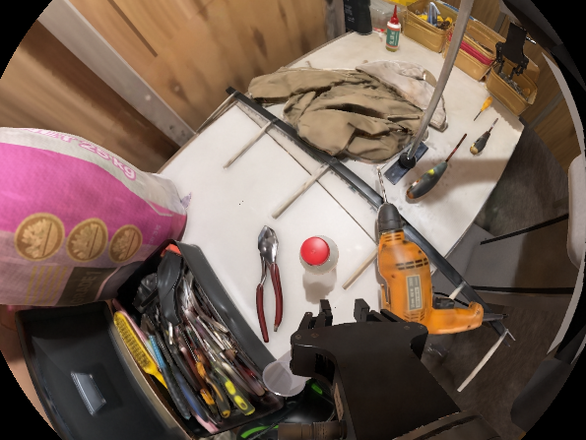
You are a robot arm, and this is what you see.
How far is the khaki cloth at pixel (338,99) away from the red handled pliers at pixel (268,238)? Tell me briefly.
Looks like 0.303 m.
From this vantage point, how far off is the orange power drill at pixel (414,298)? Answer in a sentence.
Its depth is about 0.282 m.
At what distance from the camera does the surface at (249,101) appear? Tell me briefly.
Roughly 0.486 m from the viewpoint.
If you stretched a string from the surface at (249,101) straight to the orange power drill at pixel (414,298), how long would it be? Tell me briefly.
Roughly 0.540 m.
